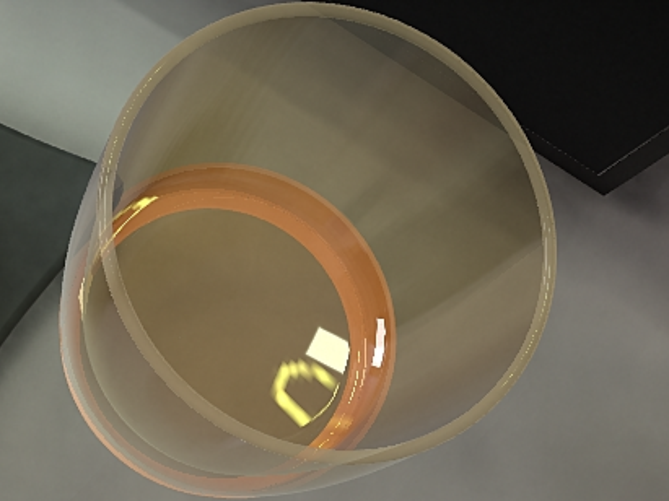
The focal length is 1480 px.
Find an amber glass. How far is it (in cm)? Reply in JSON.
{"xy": [311, 272], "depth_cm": 29.0}
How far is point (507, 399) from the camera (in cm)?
31.2
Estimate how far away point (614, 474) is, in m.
0.317
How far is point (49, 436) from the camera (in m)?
0.279
